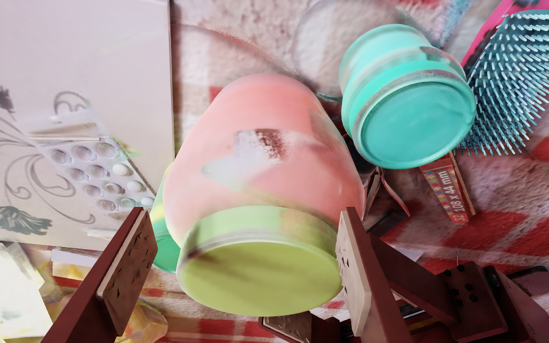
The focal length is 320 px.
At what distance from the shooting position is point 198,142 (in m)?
0.159

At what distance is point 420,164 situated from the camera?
0.188m

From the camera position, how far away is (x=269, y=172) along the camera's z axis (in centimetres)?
14.2

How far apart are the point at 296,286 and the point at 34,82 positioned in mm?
226

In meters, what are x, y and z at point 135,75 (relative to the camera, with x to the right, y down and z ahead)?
(-0.096, -0.066, 0.219)

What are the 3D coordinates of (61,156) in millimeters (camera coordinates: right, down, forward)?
(-177, -13, 265)

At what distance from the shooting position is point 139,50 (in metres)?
0.207

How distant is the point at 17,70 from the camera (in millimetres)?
217

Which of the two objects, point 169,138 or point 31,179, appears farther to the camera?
point 31,179

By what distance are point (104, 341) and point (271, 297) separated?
0.088m

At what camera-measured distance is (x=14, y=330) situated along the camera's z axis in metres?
0.409

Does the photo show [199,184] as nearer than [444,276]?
Yes

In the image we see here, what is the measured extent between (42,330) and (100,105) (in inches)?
14.04

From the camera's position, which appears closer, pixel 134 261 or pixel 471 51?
pixel 134 261

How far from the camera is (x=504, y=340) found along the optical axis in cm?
16.2

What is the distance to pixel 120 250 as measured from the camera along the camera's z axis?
0.106 m

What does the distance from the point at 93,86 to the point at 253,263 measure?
0.580 ft
